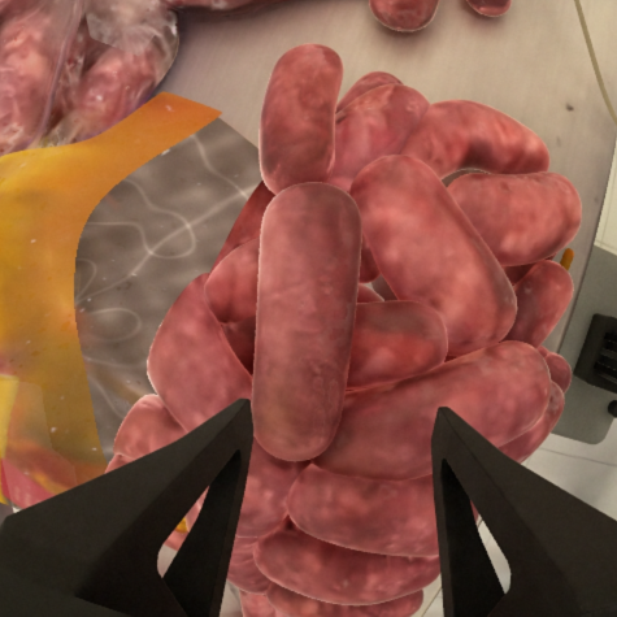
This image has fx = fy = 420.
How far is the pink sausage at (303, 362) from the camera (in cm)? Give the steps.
True span: about 10.4 cm
Edges: (298, 461), (314, 181)
Span in pixels = sqrt((314 - 298)^2 + (461 - 181)^2) = 280 px
Depth = focal length * true span / span in pixels = 420 * 10.4 / 280 = 15.6 cm
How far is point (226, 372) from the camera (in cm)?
17.4
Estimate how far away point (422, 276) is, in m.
0.16
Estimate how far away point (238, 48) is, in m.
0.26
